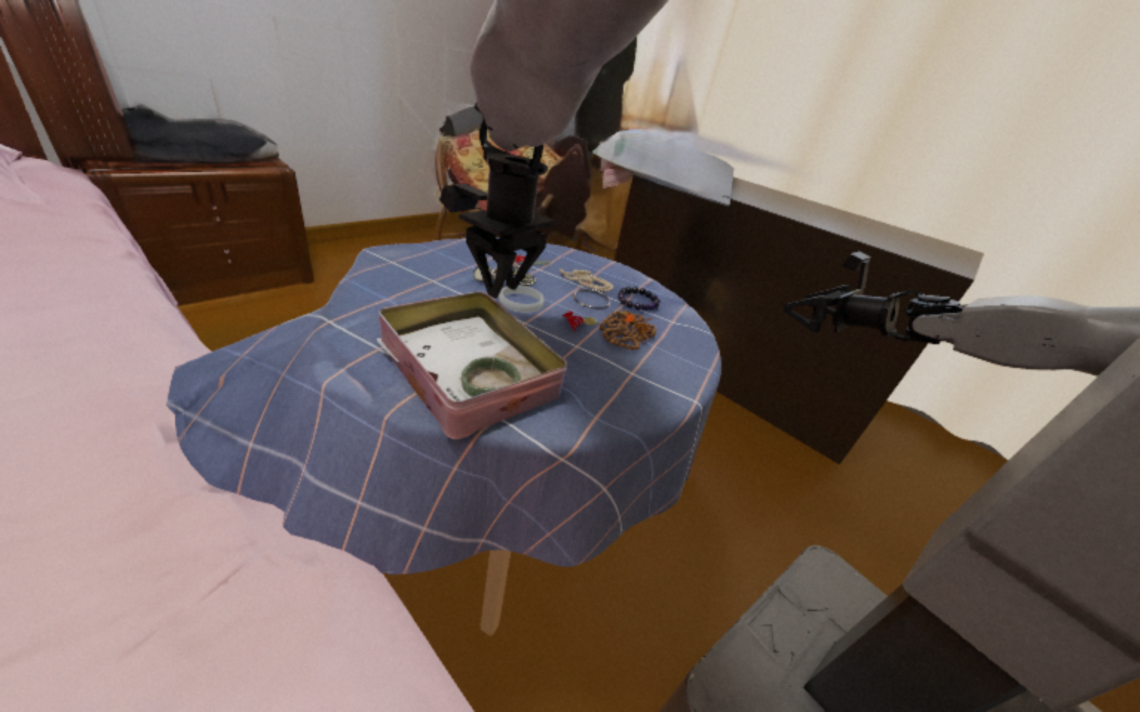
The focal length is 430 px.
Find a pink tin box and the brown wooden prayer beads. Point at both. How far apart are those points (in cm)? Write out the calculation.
Pink tin box: at (536, 390), depth ≈ 49.0 cm
Brown wooden prayer beads: at (624, 316), depth ≈ 71.2 cm
Gap in the image plane ≈ 16.5 cm
Depth gap = 71.2 − 49.0 = 22.2 cm
Total distance = √(gap in the image plane² + depth gap²) = √(16.5² + 22.2²) = 27.7 cm
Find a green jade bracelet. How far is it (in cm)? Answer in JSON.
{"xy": [480, 364], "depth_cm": 53.2}
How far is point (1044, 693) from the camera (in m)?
0.446
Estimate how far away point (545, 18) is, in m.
0.239
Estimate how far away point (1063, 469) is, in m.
0.391
